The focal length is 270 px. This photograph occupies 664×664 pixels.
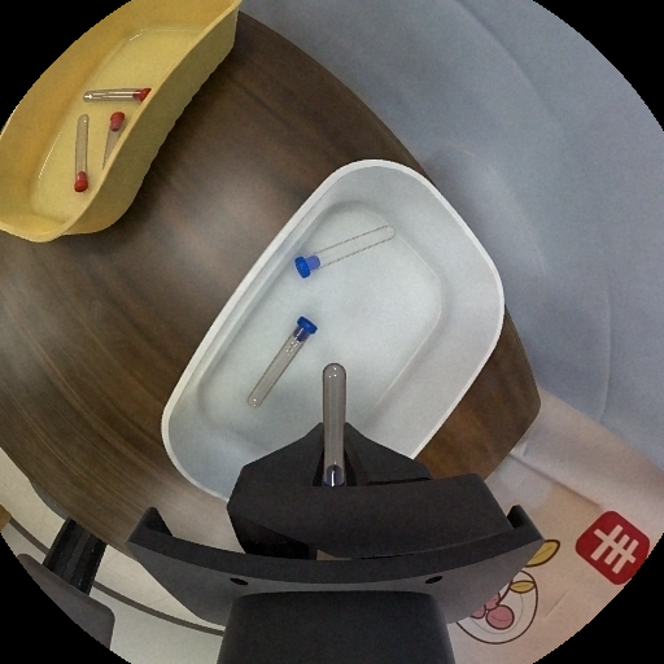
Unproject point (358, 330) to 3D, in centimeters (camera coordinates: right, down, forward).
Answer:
(2.1, -0.2, 21.1)

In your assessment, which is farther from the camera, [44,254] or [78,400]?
[78,400]

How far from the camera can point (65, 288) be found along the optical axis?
0.144 metres

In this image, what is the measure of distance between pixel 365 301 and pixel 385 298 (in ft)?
0.059

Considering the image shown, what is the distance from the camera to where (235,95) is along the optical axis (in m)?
0.147

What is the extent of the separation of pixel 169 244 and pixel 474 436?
14.63 inches

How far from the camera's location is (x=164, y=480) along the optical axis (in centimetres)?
19.9

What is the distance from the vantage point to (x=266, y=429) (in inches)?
8.26

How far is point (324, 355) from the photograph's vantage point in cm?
20.8

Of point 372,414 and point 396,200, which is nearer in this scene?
point 396,200

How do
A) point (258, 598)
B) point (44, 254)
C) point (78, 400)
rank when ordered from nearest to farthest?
point (258, 598)
point (44, 254)
point (78, 400)

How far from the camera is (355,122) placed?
0.175 metres

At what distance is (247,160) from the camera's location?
16.4 centimetres

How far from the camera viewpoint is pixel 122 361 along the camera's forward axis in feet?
0.560

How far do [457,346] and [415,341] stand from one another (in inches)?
1.52

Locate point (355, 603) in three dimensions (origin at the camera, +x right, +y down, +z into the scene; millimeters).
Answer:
(5, 52, 32)

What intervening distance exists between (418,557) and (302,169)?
22.1 cm
